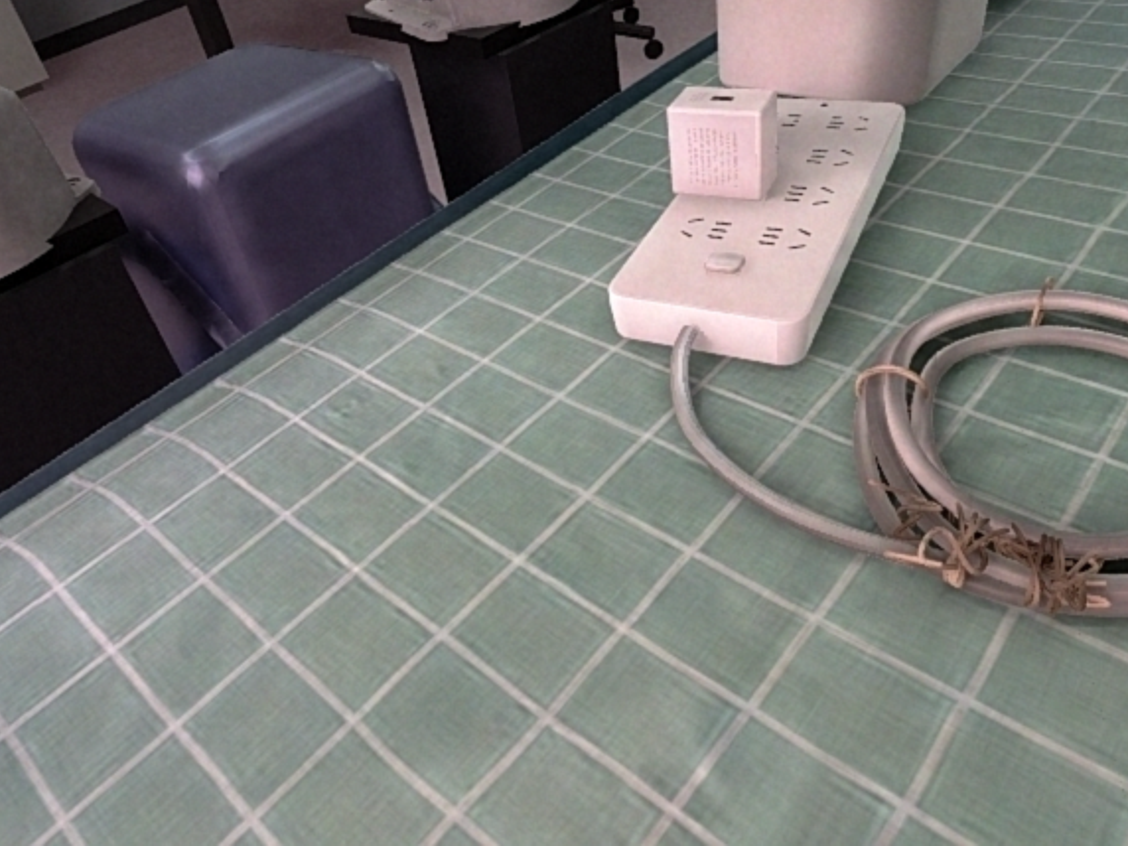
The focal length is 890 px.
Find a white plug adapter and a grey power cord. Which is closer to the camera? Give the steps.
White plug adapter: at (706, 139), depth ≈ 43.2 cm
Grey power cord: at (783, 509), depth ≈ 31.3 cm
Comparison: 31.3 < 43.2
Closer: grey power cord
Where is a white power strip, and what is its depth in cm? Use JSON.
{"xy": [815, 215], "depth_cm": 42.4}
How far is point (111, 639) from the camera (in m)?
0.32
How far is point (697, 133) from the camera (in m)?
0.43
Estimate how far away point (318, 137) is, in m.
0.67
